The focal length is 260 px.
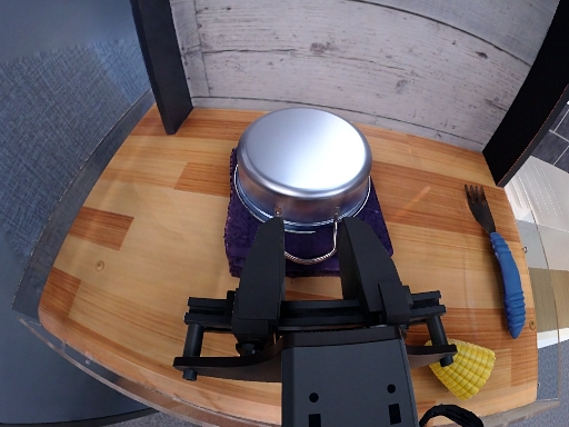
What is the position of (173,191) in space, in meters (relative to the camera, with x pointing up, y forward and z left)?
(0.017, 0.185, 0.085)

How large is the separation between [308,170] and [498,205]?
0.19m

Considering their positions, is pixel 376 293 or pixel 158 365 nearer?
pixel 376 293

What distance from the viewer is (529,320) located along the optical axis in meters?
0.12

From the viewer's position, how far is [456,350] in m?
0.07

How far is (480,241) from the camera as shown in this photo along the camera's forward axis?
0.16 meters

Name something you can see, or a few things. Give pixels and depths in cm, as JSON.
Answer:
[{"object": "silver pot", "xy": [312, 148], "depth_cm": 15.3}, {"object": "fork", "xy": [515, 315], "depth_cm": 11.7}]

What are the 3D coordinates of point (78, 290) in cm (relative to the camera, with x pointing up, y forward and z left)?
(-5.5, 13.8, 14.8)

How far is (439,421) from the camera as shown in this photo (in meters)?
0.10

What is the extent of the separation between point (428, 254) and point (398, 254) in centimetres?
2.4

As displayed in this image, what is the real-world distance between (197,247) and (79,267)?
99 millimetres

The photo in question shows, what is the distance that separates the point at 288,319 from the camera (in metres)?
0.08

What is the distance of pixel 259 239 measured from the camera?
0.333 ft

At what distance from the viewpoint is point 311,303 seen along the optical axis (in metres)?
0.09

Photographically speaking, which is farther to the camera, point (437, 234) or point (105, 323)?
point (437, 234)

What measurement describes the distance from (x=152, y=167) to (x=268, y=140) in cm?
11.2

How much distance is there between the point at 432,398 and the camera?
106 millimetres

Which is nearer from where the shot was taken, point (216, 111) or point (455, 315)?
point (455, 315)
